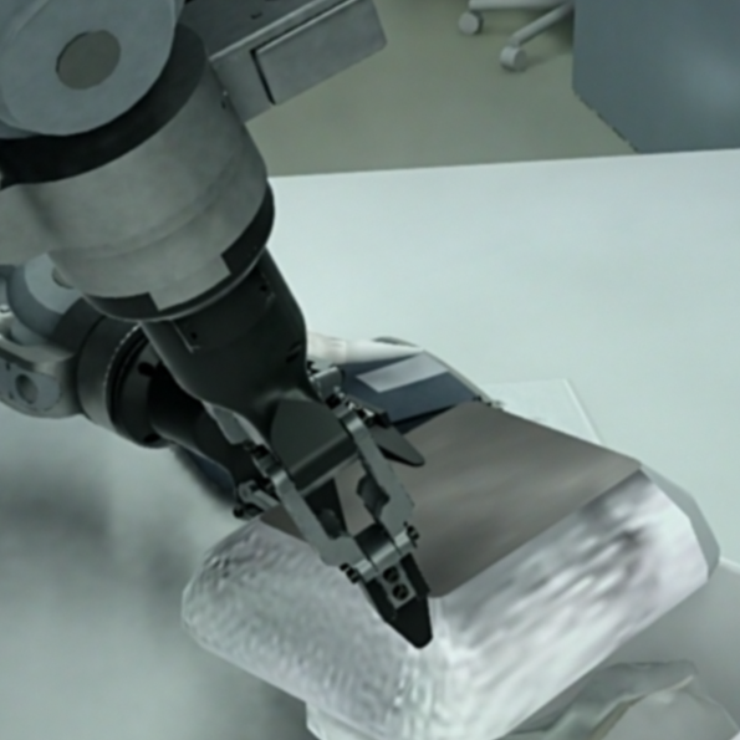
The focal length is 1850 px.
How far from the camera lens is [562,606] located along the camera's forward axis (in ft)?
2.566

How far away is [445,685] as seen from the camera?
29.11 inches

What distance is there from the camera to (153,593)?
102.4 centimetres

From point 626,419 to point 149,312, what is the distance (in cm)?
67.3

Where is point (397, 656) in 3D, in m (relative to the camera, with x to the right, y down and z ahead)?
(0.011, 0.115, 0.747)

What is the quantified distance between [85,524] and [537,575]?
1.283 feet

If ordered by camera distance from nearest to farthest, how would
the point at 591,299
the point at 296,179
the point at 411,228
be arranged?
the point at 591,299, the point at 411,228, the point at 296,179

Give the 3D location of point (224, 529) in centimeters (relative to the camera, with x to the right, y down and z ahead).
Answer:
(-8.5, 9.3, 108.6)

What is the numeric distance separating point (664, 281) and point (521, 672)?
696mm

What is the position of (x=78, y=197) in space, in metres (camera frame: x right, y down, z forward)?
(-0.084, -0.050, 0.534)

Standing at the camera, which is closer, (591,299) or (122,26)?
(122,26)

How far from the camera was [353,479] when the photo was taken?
84.4cm

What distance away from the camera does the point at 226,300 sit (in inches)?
23.12

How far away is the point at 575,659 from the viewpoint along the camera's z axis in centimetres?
78.1

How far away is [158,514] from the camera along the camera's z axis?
110.3 centimetres

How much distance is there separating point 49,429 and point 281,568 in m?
0.445

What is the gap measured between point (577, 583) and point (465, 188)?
844 millimetres

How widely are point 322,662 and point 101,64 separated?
1.117ft

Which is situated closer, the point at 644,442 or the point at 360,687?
the point at 360,687

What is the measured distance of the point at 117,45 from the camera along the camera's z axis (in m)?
0.499

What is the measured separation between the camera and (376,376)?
1.208 m

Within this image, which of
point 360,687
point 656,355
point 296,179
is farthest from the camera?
point 296,179

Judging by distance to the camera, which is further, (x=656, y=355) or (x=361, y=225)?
(x=361, y=225)
